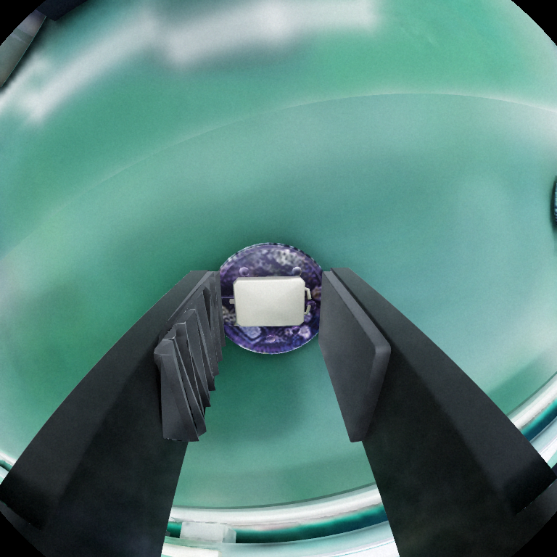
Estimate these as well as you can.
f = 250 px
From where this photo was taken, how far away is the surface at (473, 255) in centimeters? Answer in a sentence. From the viewpoint of this photo, the surface at (473, 255) is 9.3 centimeters away.
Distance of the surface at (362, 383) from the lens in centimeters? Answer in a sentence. The distance between the lens and the surface at (362, 383) is 4.3 centimeters.
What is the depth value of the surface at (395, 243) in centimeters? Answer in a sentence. The camera's distance to the surface at (395, 243) comes out to 9.1 centimeters.
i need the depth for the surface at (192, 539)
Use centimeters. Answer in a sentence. The camera sees the surface at (192, 539) at a depth of 15.5 centimeters.
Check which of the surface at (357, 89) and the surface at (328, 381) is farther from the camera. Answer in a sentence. Of the surface at (357, 89) and the surface at (328, 381), the more distant from the viewpoint is the surface at (328, 381).
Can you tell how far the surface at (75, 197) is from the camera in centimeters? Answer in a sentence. The surface at (75, 197) has a depth from the camera of 7.9 centimeters.
